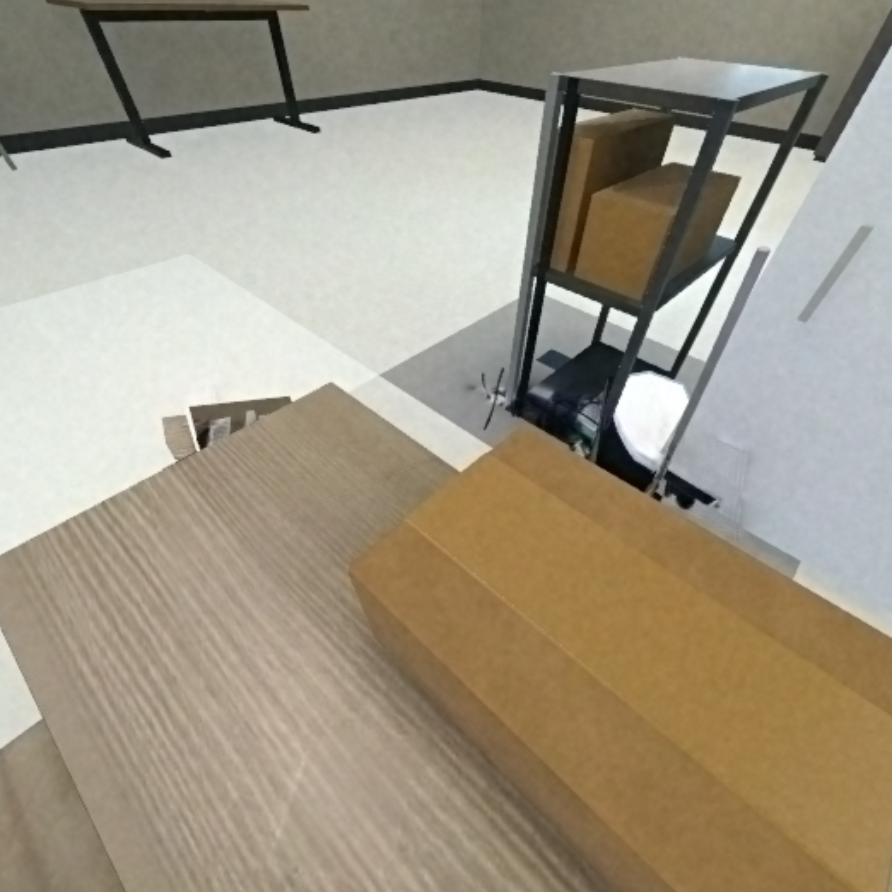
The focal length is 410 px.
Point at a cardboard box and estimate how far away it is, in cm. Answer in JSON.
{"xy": [771, 691], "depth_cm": 11.2}
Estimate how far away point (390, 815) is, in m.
0.144
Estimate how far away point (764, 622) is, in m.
0.125
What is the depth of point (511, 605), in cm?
12.5
